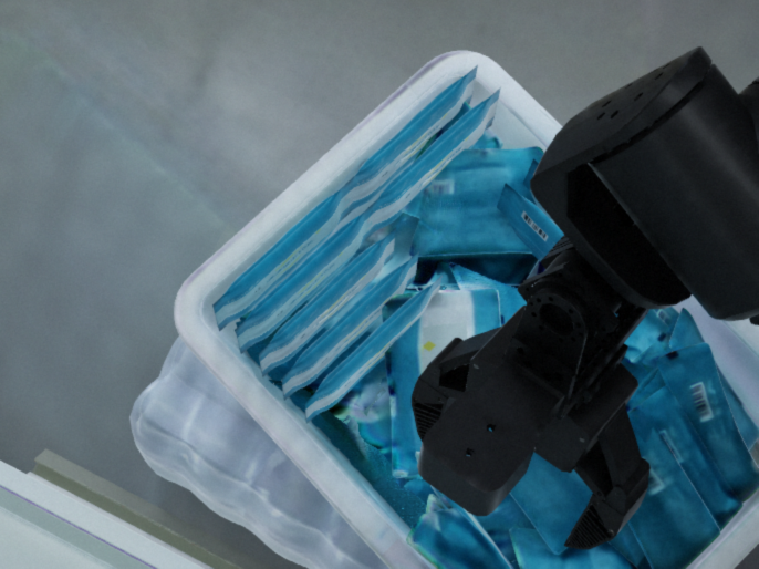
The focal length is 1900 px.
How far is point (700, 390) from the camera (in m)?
1.39
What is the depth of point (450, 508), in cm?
133.3
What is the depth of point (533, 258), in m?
1.46
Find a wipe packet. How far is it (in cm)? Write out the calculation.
Position in the image: (689, 375)
Edge pixels: (680, 348), (742, 503)
Span in the image = sqrt((742 - 680)**2 + (503 - 348)**2) = 167 px
Real span ~ 12.7 cm
Distance = focal length * real span / span in the image = 1900 * 12.7 / 167 = 144.5 cm
